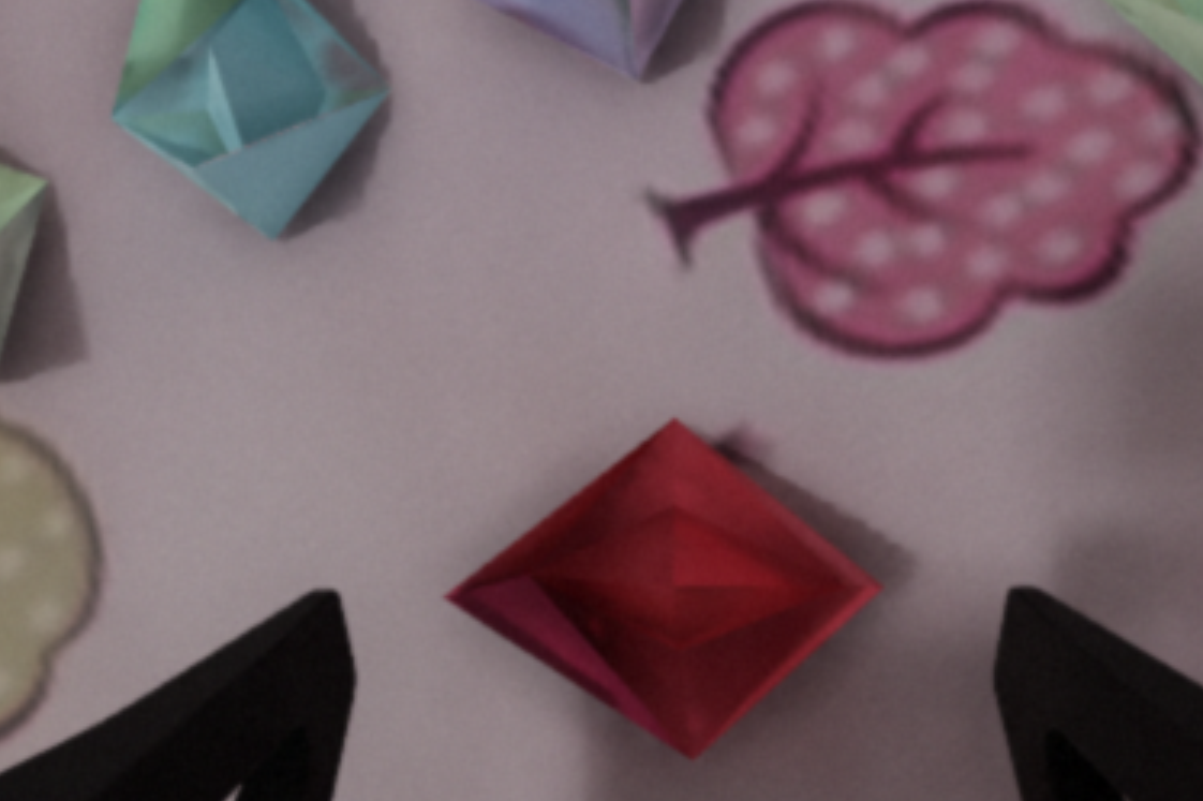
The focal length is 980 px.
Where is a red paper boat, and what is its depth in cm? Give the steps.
Location: (664, 609)
Endpoints: (559, 507), (778, 684)
Size in pixels = sqrt((778 - 559)**2 + (684 - 507)**2) = 282 px
Real size ~ 4.3 cm
Depth = focal length * real size / size in pixels = 980 * 4.3 / 282 = 14.9 cm
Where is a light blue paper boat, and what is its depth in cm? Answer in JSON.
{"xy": [201, 91], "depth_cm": 18.1}
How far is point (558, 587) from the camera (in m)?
0.161
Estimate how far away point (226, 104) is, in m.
0.163
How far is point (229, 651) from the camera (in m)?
0.091
